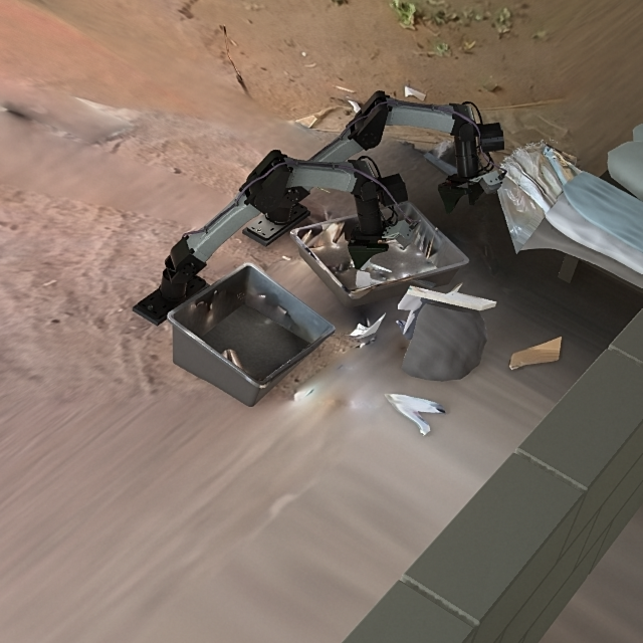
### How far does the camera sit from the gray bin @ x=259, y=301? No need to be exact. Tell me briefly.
Depth: 13 ft.

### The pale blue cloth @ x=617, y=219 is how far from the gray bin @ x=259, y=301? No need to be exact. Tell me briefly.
That's roughly 3 ft.

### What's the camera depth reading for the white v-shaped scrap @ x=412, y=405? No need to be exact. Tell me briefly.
I'd estimate 12 ft.

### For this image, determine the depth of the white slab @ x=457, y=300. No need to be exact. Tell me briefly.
12 ft or so.

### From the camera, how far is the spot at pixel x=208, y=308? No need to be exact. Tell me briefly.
Its depth is about 12 ft.

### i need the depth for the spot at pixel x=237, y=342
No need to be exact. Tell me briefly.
Roughly 12 ft from the viewpoint.

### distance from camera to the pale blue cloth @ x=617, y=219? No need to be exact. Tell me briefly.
Estimated at 13 ft.

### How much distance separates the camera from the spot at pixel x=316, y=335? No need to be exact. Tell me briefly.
Roughly 12 ft from the viewpoint.

